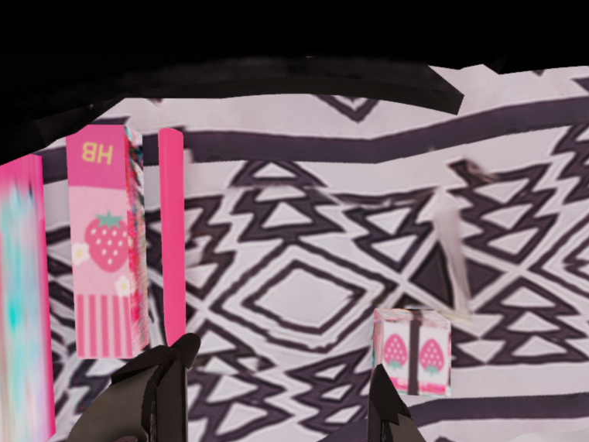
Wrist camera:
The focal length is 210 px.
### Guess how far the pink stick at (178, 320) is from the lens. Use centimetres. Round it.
It's 16 cm away.

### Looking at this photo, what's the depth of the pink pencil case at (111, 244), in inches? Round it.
It's roughly 6 in from the lens.

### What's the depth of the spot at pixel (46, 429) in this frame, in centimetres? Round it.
About 16 cm.

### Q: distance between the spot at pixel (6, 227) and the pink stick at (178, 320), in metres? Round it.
Around 0.13 m, point to point.

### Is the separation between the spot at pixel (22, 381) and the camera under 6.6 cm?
no

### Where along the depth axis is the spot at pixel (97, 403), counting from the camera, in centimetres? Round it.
Depth: 6 cm.

